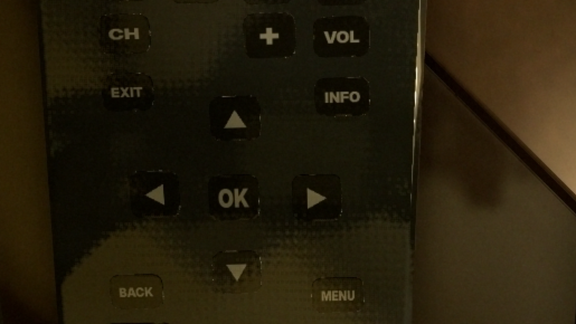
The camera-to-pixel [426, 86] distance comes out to 13.4 cm.
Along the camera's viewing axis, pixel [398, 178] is 11.1 cm out.
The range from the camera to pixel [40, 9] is 10.8 cm.
